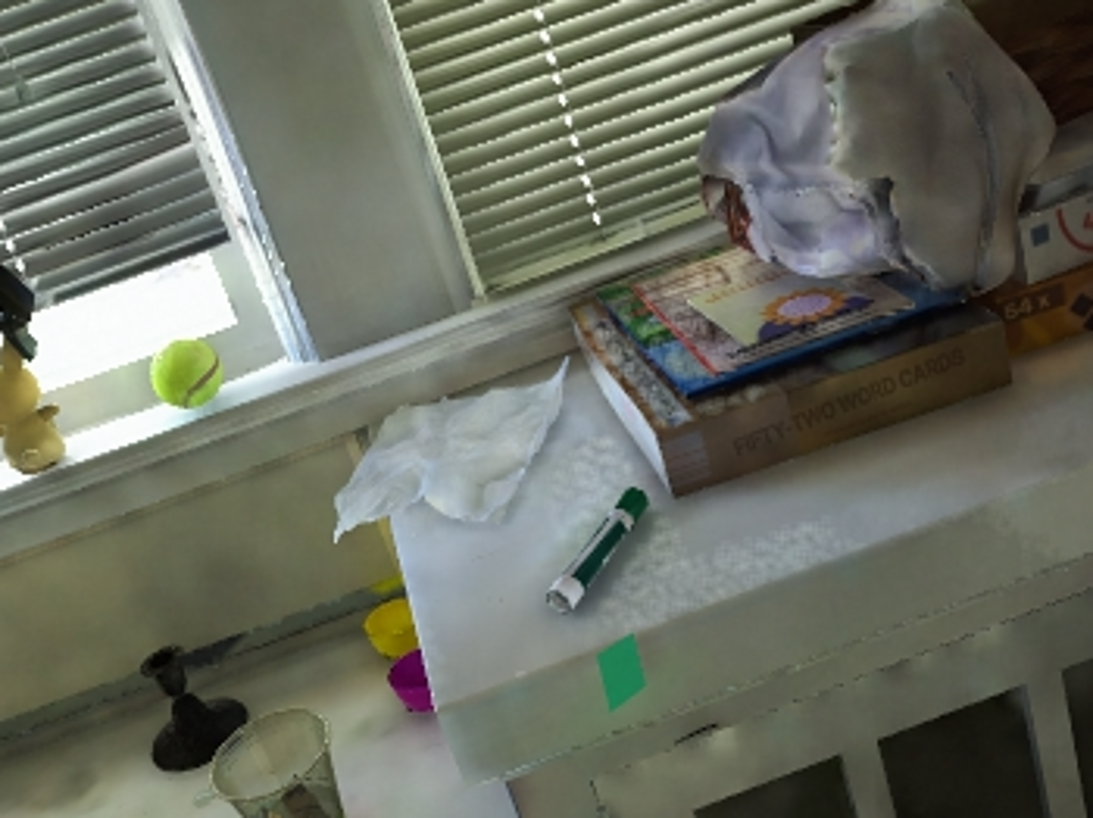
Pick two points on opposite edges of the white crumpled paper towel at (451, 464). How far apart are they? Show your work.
Real size ≈ 18.5 cm
Edges: (334, 499), (546, 436)
Apparent size = √((546 - 334)² + (499 - 436)²) = 221 px
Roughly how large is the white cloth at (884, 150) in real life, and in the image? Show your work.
Real size ≈ 22.3 cm
Edges: (792, 46), (1000, 283)
Apparent size = √((1000 - 792)² + (283 - 46)²) = 315 px
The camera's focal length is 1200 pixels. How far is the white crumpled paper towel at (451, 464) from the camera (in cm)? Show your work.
Depth = focal length × real size / apparent size = 1200 × 18.5 / 221 = 100.5 cm
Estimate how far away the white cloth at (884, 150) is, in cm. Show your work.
Depth = focal length × real size / apparent size = 1200 × 22.3 / 315 = 85.0 cm
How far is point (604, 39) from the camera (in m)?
1.058
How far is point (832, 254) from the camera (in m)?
0.889
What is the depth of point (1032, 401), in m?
0.799
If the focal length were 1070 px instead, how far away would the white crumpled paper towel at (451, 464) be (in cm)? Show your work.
Depth = focal length × real size / apparent size = 1070 × 18.5 / 221 = 89.6 cm
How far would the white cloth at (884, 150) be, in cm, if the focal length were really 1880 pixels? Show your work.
Depth = focal length × real size / apparent size = 1880 × 22.3 / 315 = 133.1 cm
